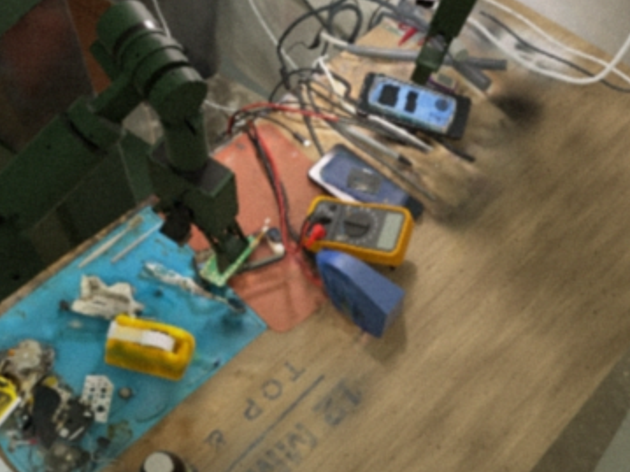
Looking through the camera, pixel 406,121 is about 1.52 m away.
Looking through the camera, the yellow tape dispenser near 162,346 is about 1.31 m away.
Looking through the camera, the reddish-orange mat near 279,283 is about 1.42 m away.
